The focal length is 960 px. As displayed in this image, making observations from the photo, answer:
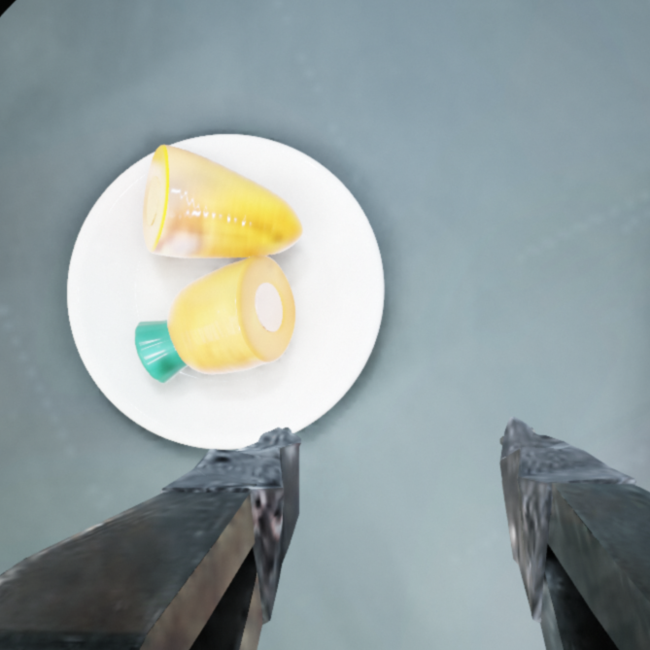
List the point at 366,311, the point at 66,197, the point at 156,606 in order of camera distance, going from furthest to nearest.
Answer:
the point at 66,197 > the point at 366,311 > the point at 156,606

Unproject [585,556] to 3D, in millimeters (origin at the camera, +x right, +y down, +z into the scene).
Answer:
(31, 27, 111)

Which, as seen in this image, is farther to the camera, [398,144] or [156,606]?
[398,144]

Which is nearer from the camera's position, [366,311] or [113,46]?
[366,311]

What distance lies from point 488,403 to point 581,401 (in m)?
0.030

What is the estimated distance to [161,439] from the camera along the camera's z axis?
313 millimetres

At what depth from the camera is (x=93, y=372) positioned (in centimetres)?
30.5

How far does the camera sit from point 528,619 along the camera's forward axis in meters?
0.299

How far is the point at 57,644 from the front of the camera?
86mm

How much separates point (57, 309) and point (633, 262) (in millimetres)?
189

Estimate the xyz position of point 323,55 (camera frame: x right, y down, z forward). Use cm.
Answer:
(0.0, -8.9, 32.2)

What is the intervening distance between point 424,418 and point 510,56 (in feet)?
0.402

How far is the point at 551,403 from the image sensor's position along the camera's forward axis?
0.305 meters

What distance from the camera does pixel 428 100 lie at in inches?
12.51

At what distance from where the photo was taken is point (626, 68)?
1.031 ft

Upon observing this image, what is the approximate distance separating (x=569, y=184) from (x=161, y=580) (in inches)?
9.63

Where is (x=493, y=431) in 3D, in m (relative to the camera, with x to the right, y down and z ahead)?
(0.054, 0.035, 0.306)

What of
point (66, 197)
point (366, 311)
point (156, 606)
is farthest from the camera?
point (66, 197)

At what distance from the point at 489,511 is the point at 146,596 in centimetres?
22.2

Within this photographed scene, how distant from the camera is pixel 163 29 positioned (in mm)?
327

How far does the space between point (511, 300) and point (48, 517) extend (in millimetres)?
166

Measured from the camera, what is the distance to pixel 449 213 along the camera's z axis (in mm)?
314

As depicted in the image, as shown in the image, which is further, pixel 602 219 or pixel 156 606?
pixel 602 219
